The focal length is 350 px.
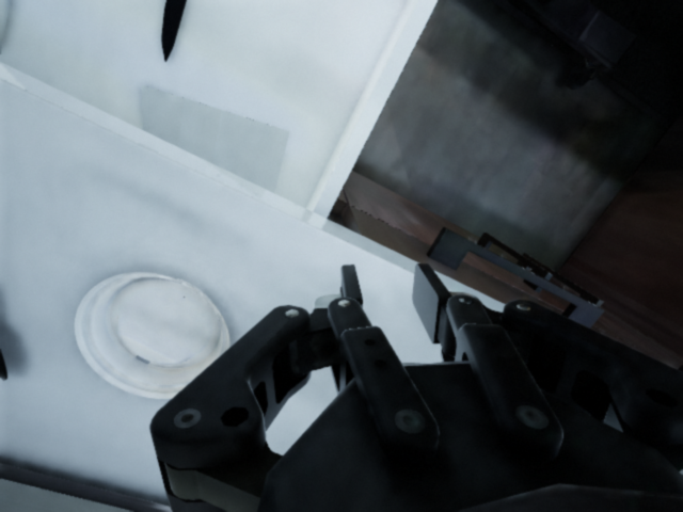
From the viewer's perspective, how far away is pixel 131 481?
285 millimetres

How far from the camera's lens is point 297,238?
0.220m

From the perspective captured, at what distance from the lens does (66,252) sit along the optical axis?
21.4 cm

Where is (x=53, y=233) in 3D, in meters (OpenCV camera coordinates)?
(-0.175, -0.014, 0.210)

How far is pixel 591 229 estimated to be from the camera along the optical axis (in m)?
1.067

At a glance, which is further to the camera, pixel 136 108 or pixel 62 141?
pixel 136 108

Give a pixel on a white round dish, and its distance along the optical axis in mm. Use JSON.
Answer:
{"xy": [136, 335], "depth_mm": 233}

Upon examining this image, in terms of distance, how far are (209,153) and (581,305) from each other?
428mm

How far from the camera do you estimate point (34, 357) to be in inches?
9.42

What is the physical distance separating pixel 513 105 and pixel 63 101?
1113mm

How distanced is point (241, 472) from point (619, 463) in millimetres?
76

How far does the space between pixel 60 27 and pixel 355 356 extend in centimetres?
39.2

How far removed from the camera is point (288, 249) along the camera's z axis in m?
0.222

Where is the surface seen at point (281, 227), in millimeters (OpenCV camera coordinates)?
(-38, -18, 217)

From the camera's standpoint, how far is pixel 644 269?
874 millimetres

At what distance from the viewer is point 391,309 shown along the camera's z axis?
0.795 ft

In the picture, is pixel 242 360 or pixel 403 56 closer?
pixel 242 360

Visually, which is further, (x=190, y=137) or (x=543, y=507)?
(x=190, y=137)

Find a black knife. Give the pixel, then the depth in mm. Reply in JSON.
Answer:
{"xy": [174, 13], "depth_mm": 296}
